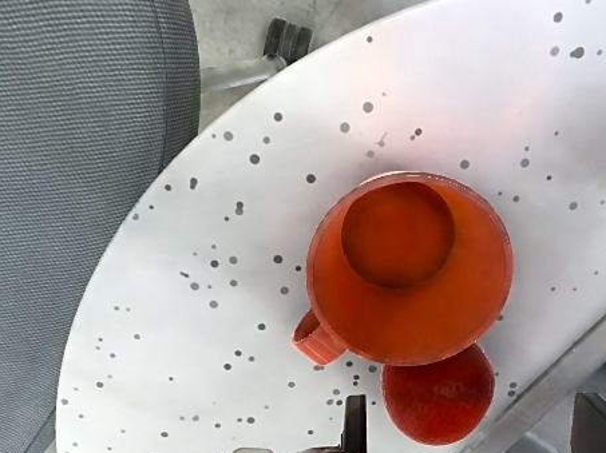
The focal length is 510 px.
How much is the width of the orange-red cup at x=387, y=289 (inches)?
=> 2.3 in.
